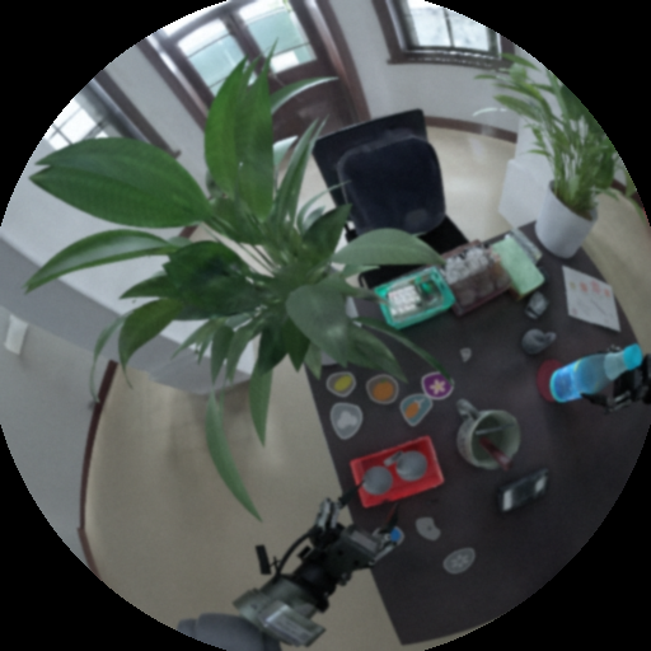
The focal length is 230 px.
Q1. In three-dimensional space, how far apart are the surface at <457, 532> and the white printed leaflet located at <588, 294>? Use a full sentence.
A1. The surface at <457, 532> and the white printed leaflet located at <588, 294> are 64.2 centimeters apart.

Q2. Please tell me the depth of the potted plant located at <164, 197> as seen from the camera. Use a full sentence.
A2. The potted plant located at <164, 197> has a depth from the camera of 11.7 centimeters.

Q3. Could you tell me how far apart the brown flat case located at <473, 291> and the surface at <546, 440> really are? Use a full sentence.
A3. As the crow flies, the brown flat case located at <473, 291> to the surface at <546, 440> is 35.9 centimeters.

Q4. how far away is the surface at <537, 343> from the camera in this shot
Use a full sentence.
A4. The distance from the camera to the surface at <537, 343> is 32.6 centimeters.

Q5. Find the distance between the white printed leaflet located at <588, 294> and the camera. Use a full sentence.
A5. The depth at the white printed leaflet located at <588, 294> is 32.3 centimeters.

